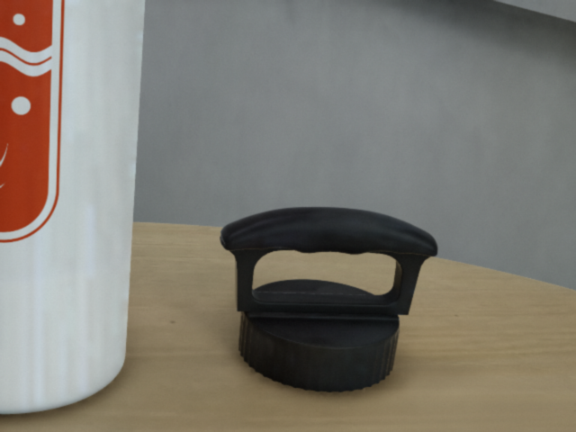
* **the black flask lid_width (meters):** 0.076
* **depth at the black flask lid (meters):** 0.426
